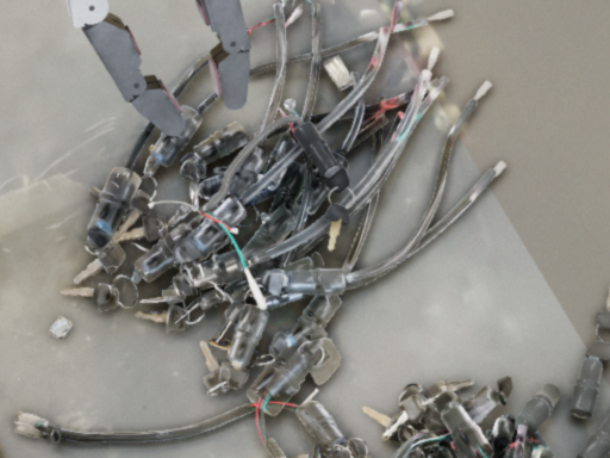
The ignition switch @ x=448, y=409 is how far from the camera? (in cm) Approx. 222 centimetres.
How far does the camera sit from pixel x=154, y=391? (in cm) Approx. 229 centimetres.
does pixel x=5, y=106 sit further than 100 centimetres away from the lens Yes.
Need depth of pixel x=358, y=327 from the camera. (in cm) Approx. 232 centimetres.
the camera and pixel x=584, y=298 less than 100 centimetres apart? No.
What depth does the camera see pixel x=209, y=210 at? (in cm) Approx. 231 centimetres.
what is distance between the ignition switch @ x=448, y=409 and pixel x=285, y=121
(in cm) Approx. 33 centimetres.
